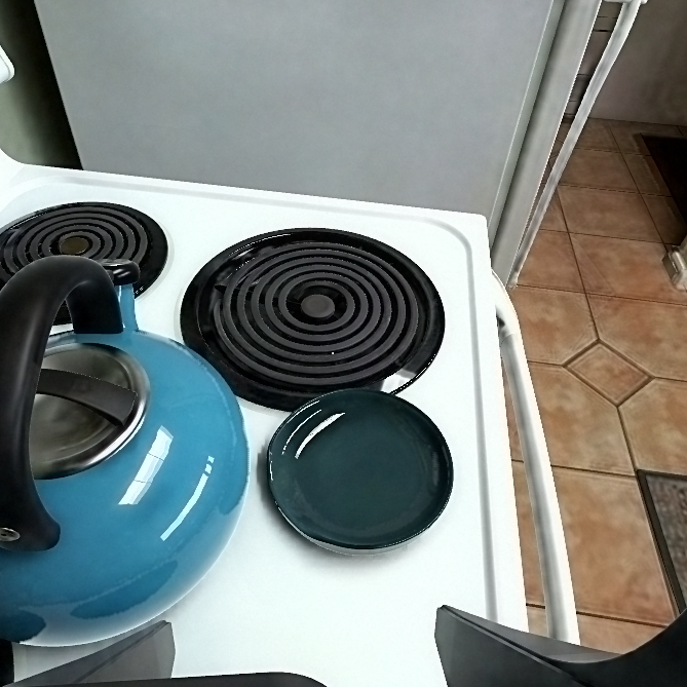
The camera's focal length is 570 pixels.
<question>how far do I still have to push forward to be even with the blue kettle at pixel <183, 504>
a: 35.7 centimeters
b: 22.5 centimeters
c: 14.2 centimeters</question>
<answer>c: 14.2 centimeters</answer>
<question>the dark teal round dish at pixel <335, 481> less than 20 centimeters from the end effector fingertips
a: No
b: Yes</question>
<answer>a: No</answer>
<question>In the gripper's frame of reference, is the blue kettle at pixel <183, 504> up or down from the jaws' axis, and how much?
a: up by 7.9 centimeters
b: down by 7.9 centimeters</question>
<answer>b: down by 7.9 centimeters</answer>
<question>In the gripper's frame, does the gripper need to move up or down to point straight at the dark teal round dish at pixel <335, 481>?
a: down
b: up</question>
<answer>a: down</answer>
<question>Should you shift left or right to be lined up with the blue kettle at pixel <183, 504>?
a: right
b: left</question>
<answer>b: left</answer>
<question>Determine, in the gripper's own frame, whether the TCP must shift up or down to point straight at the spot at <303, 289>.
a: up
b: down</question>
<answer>b: down</answer>
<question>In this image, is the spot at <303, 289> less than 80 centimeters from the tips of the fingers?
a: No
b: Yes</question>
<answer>b: Yes</answer>
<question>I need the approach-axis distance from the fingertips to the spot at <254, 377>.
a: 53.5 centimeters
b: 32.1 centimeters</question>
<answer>b: 32.1 centimeters</answer>
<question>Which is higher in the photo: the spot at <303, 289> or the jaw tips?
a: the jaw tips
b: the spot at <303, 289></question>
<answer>b: the spot at <303, 289></answer>
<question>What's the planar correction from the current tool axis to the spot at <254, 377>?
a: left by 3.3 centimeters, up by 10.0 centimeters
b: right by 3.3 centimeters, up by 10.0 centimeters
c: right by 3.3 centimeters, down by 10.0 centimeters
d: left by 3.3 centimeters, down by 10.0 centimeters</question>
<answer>d: left by 3.3 centimeters, down by 10.0 centimeters</answer>
